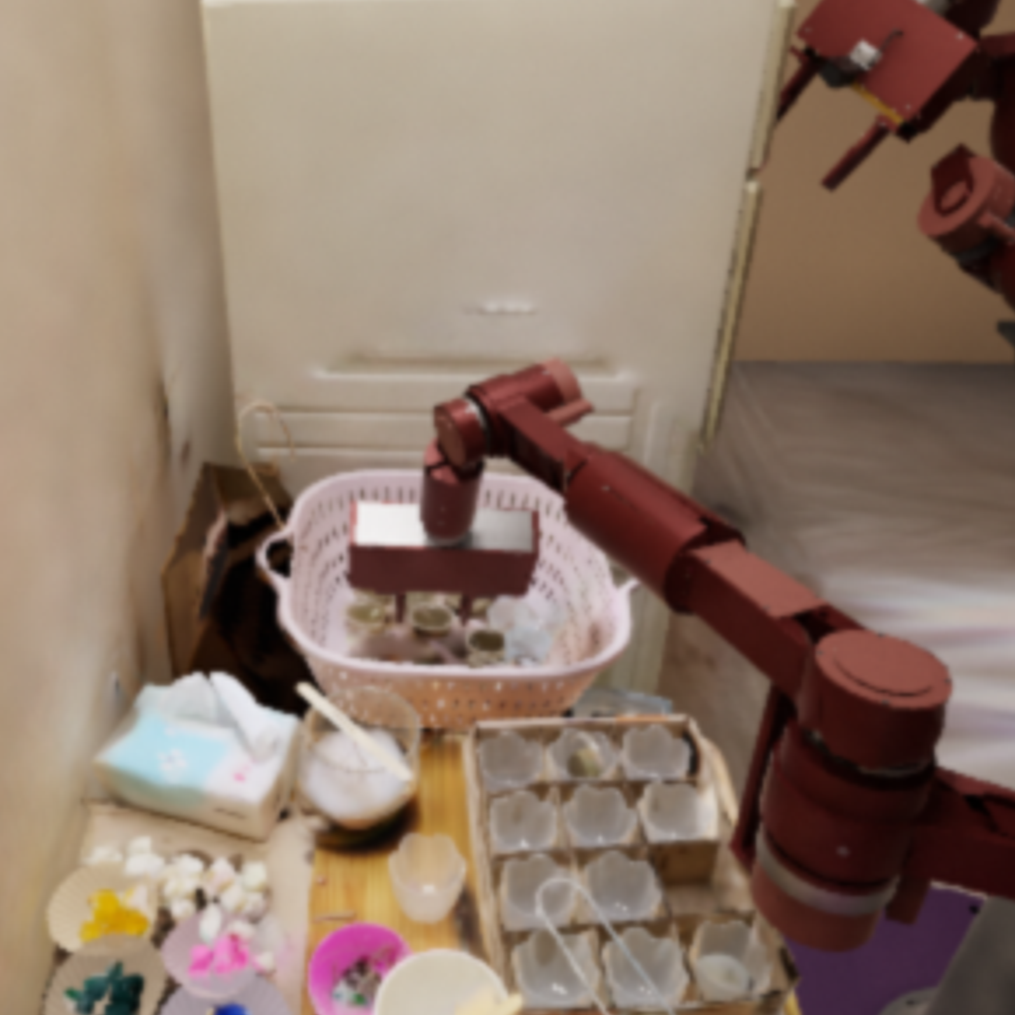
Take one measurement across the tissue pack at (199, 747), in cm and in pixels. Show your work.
True size ≈ 12.0 cm
Edge pixels: (180, 822), (219, 672)
Apparent size = √((219 − 180)² + (822 − 672)²) = 155 px
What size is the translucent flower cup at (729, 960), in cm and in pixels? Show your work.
True size ≈ 5.0 cm
Edge pixels: (689, 960), (765, 960)
Apparent size = 765 − 689 = 76 px
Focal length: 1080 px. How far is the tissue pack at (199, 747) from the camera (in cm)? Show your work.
Distance from the camera = focal length × true size / apparent size = 1080 × 12.0 / 155 = 83.6 cm
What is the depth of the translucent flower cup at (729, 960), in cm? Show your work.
Distance from the camera = focal length × true size / apparent size = 1080 × 5.0 / 76 = 71.1 cm
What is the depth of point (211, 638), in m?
1.103
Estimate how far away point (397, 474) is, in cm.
111.7
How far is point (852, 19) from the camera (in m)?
1.040
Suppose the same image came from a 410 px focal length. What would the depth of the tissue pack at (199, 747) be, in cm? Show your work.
Distance from the camera = focal length × true size / apparent size = 410 × 12.0 / 155 = 31.7 cm
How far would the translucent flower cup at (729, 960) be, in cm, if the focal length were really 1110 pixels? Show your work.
Distance from the camera = focal length × true size / apparent size = 1110 × 5.0 / 76 = 73.0 cm
